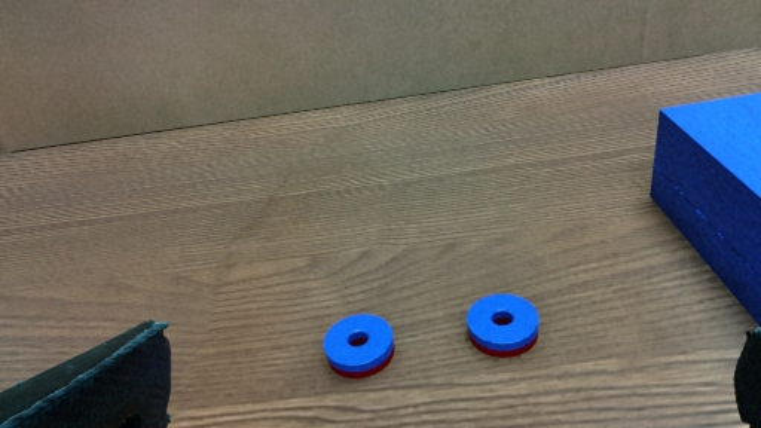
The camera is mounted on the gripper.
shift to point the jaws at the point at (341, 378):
3 cm to the left / 16 cm down
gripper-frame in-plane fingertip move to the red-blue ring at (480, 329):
4 cm to the right / 13 cm down
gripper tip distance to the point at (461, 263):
29 cm
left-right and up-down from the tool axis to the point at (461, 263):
4 cm to the right / 14 cm down
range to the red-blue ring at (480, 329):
32 cm
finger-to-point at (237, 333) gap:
29 cm
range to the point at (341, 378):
32 cm
